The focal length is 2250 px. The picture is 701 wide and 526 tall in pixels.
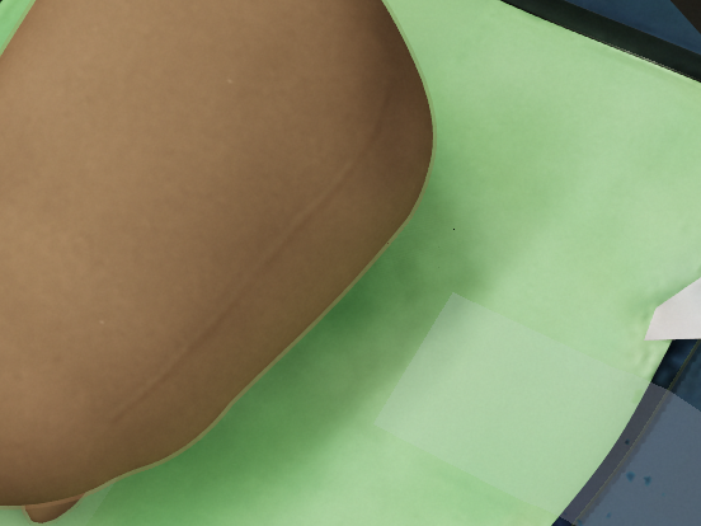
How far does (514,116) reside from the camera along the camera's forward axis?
0.77 metres

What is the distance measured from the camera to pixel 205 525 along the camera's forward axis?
2.329 ft

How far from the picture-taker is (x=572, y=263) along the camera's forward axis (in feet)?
2.42

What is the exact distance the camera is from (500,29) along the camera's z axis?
31.14 inches

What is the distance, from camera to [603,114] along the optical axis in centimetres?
76.6

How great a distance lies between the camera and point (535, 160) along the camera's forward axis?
761 mm

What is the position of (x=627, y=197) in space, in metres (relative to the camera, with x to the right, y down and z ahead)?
(0.092, -0.022, 0.747)

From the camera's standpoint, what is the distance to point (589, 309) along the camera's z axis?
72.8 centimetres

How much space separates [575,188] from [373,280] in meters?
0.07

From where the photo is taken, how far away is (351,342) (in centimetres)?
73.6

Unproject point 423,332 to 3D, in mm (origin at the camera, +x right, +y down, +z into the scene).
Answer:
(24, 23, 733)

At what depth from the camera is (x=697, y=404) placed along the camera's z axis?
2.321ft

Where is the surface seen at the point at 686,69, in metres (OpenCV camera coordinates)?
(0.115, -0.066, 0.769)
